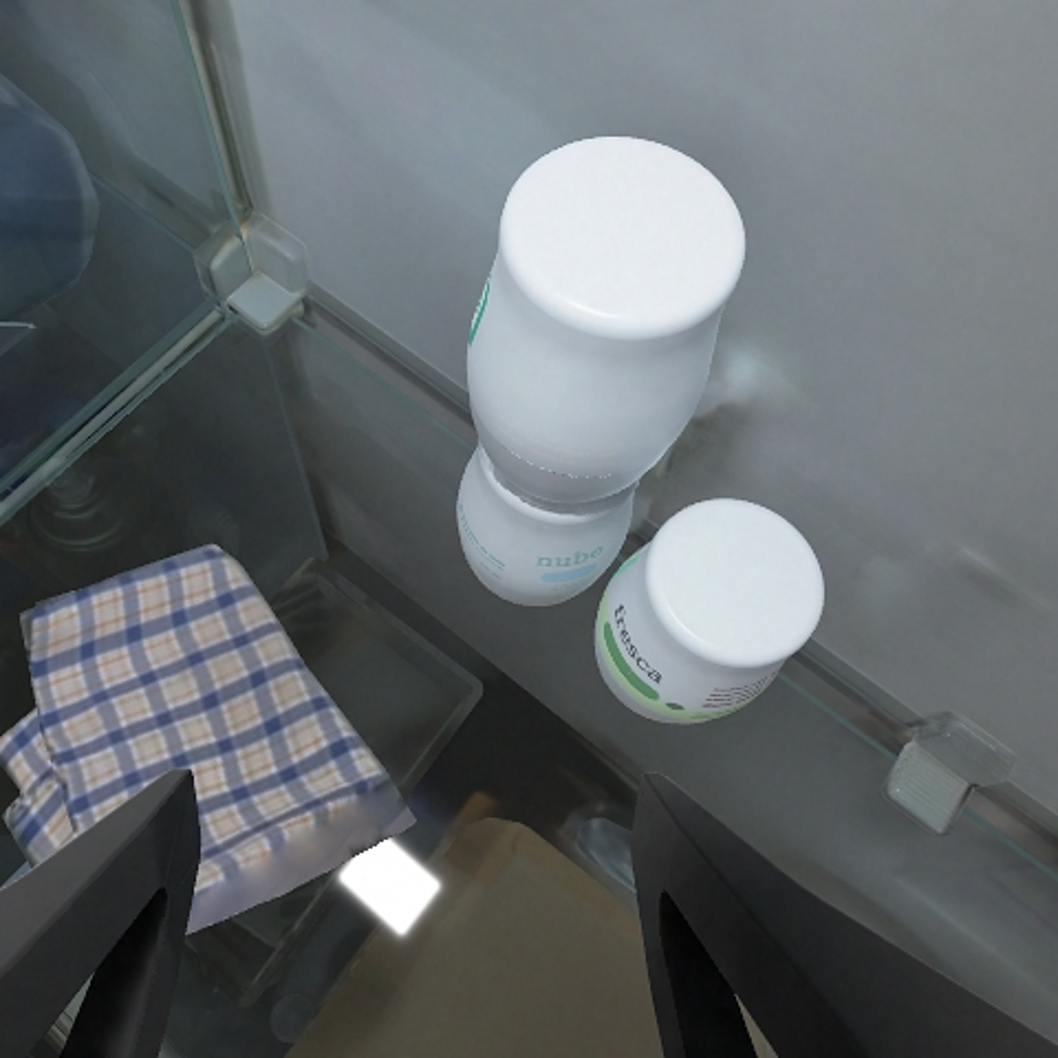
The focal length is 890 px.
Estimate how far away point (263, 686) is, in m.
0.288
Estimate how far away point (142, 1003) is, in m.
0.099
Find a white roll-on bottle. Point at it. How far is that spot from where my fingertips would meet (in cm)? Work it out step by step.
Where the fingertips would meet: pixel (417, 807), depth ≈ 11.9 cm
White roll-on bottle: pixel (664, 616), depth ≈ 22.5 cm
Forward = object depth - fingertip depth = 22.5 - 11.9 = 10.6 cm
Right of the fingertips ≈ 5.9 cm
Down from the fingertips ≈ -1.5 cm
Distance = √(forward² + right² + down²) = √(10.6² + 5.9² + (-1.5)²) = 12.2 cm
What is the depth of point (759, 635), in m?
0.222
